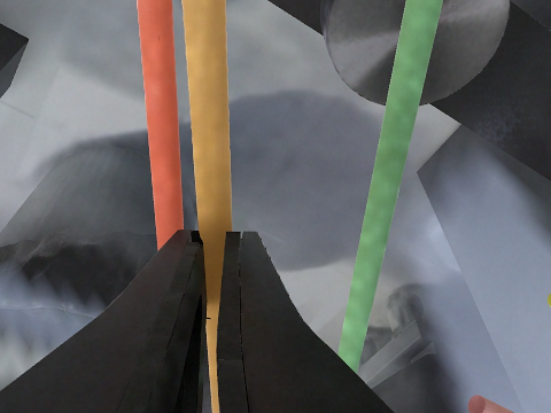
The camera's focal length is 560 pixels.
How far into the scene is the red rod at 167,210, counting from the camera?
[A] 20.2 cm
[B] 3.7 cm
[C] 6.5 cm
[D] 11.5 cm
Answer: [D] 11.5 cm
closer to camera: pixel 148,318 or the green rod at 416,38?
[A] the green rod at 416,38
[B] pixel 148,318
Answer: [B] pixel 148,318
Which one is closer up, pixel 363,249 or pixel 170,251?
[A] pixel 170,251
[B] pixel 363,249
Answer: [A] pixel 170,251
